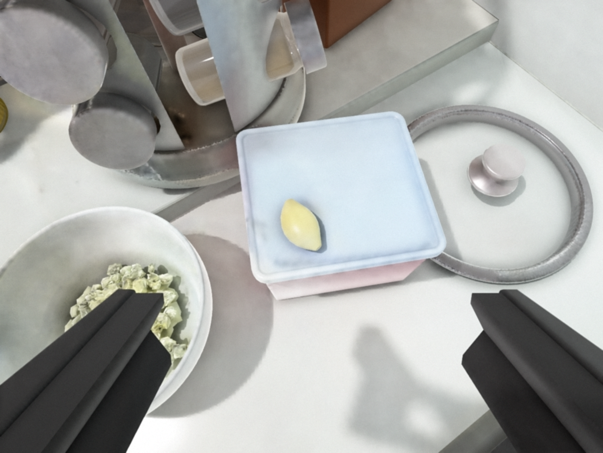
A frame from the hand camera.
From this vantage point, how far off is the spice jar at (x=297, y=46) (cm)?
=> 23.9 cm.
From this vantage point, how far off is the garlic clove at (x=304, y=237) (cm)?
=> 19.8 cm.
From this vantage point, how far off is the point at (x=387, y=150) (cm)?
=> 23.3 cm.
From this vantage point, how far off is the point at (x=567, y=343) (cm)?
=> 7.3 cm.
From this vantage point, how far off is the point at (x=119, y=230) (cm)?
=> 24.7 cm.
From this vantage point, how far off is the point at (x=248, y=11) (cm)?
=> 20.7 cm.
